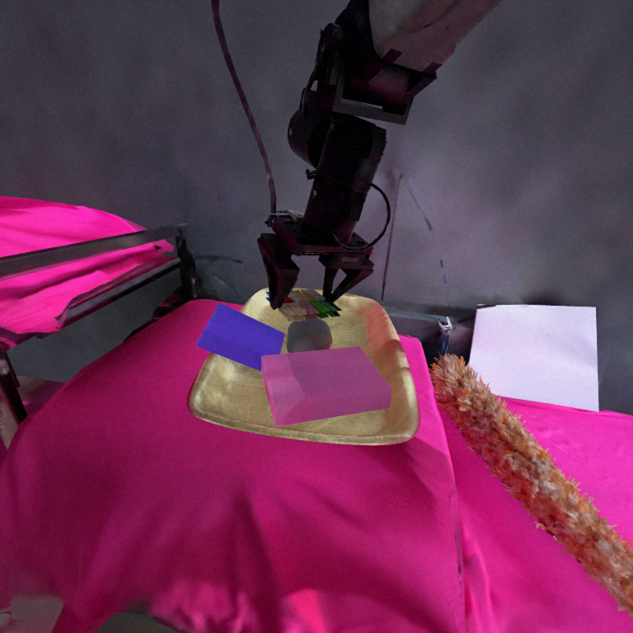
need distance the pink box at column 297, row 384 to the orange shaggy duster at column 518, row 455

0.297m

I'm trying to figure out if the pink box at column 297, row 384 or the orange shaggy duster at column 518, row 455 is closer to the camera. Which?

the pink box

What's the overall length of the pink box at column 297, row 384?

0.125m

